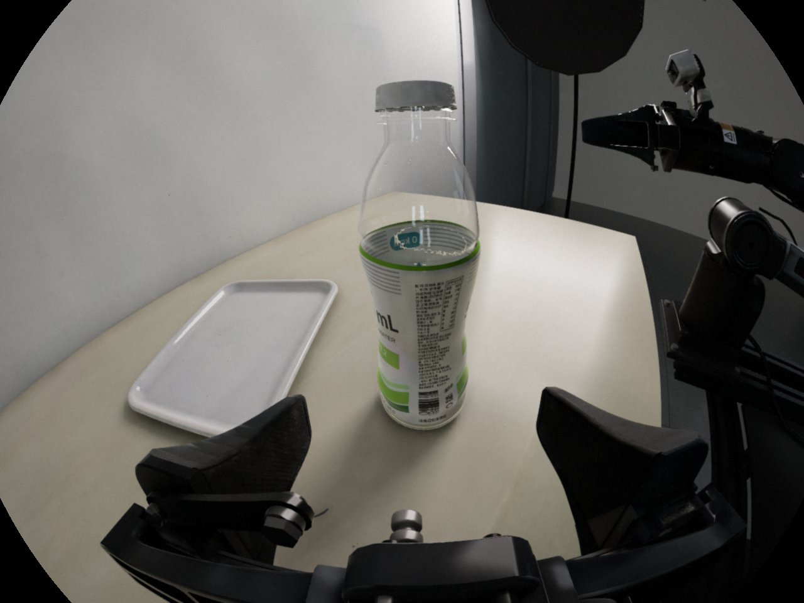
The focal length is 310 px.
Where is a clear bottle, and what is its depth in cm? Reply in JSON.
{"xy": [410, 227], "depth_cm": 13.7}
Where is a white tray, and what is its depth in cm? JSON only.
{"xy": [261, 326], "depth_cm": 34.3}
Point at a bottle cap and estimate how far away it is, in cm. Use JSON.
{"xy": [414, 97], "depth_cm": 11.5}
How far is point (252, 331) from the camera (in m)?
0.334
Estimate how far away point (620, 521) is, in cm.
5.1
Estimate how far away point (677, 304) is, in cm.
27.6
